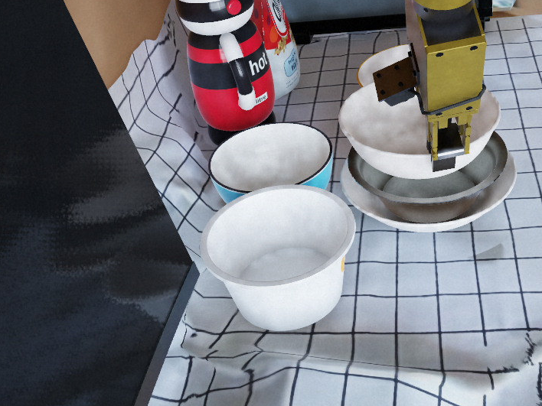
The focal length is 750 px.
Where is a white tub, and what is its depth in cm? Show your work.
Position in the image: (298, 245)
Opposite edges: (230, 294), (348, 206)
Apparent span = √((348 − 230)² + (294 − 206)²) = 147 px
Real span ≈ 13.7 cm
Distance = focal length × real span / apparent span = 750 × 13.7 / 147 = 69.9 cm
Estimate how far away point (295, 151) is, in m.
0.880
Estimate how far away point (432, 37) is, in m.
0.496
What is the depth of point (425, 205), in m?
0.745
